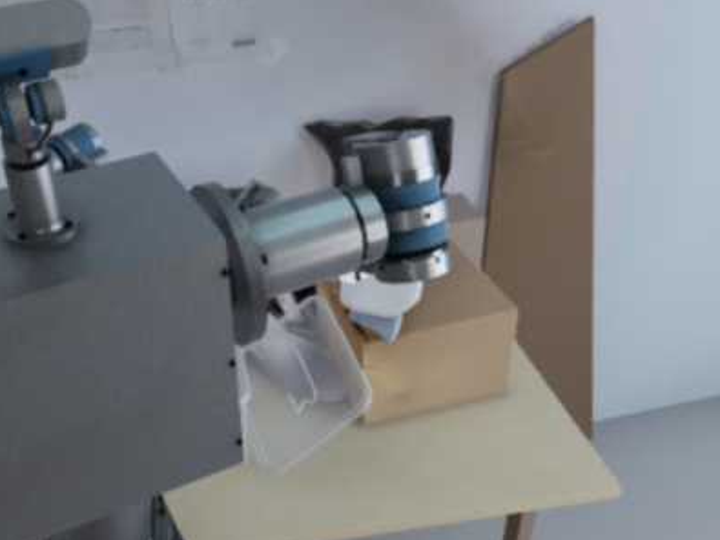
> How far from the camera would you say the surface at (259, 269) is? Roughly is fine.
31 inches.
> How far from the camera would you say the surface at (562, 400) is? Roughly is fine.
103 inches.
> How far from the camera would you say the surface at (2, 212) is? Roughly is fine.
30 inches.
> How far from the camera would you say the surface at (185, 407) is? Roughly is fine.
32 inches.
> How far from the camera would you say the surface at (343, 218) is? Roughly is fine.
34 inches.
